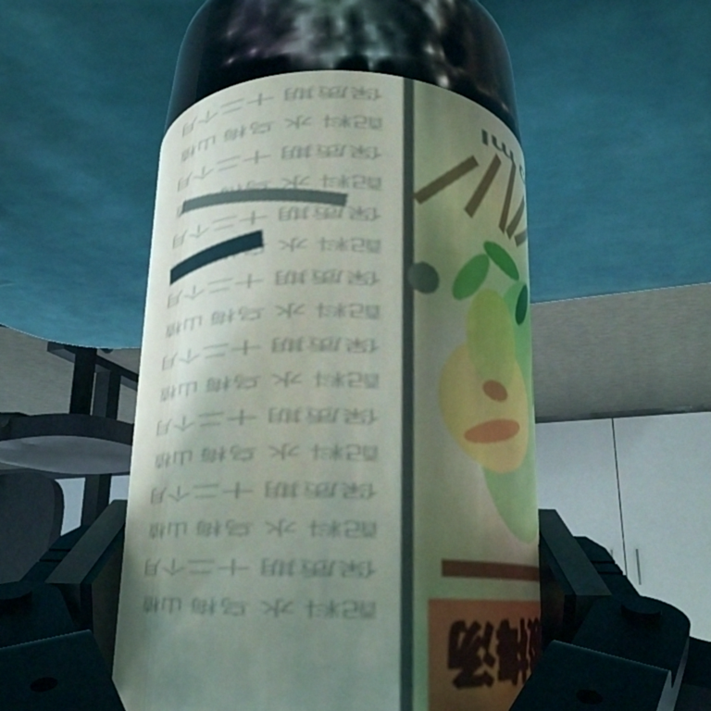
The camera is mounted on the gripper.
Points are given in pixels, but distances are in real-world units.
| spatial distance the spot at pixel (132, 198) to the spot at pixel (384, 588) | 8.1 inches |
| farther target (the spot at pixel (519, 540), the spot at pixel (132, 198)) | the spot at pixel (132, 198) |
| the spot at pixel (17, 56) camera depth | 8.2 inches |
